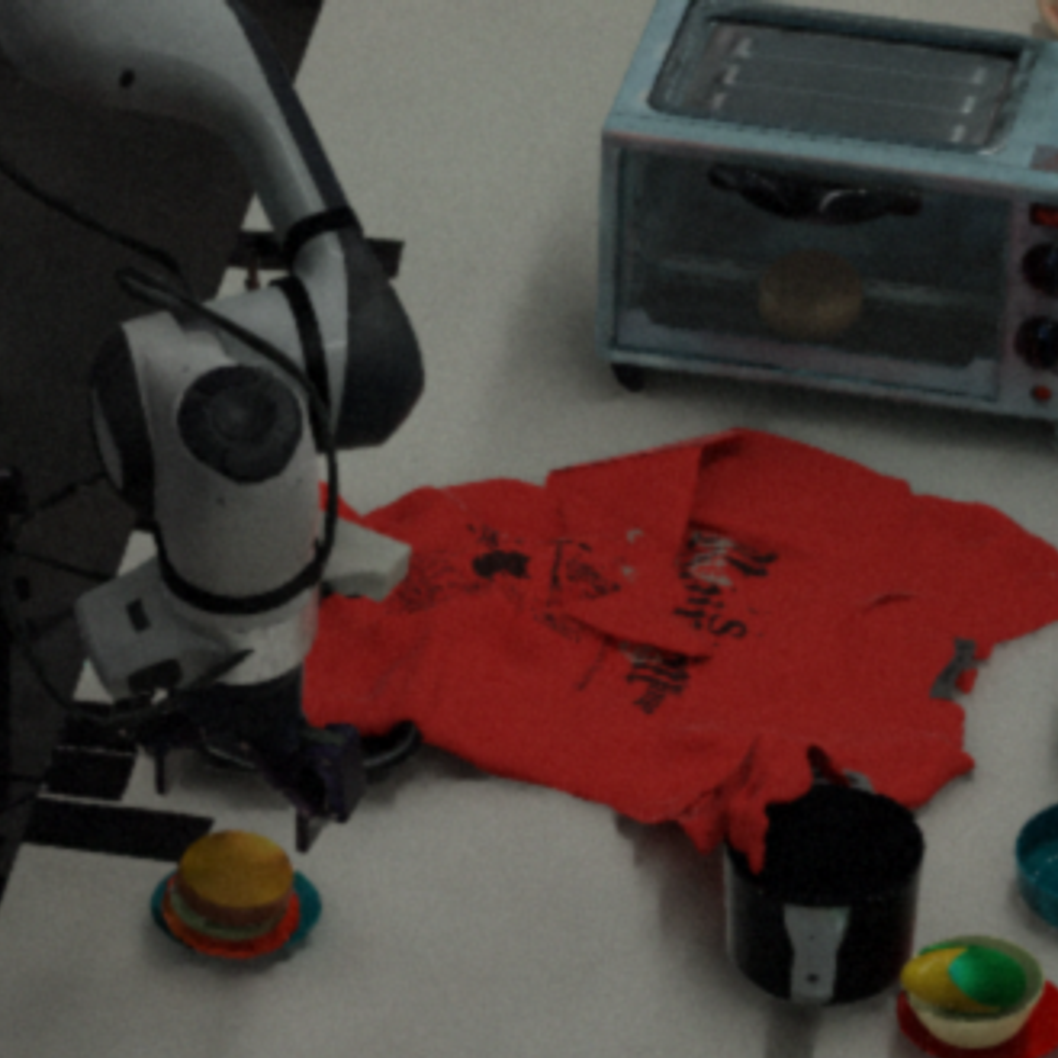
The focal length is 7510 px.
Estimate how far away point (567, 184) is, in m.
5.067
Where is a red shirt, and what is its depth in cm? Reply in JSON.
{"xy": [554, 609], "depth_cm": 461.1}
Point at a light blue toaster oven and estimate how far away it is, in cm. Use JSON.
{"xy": [924, 294], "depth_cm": 473.7}
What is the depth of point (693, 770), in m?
4.479
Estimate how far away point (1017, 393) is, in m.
4.758
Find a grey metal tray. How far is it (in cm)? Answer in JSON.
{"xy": [911, 78], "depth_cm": 479.2}
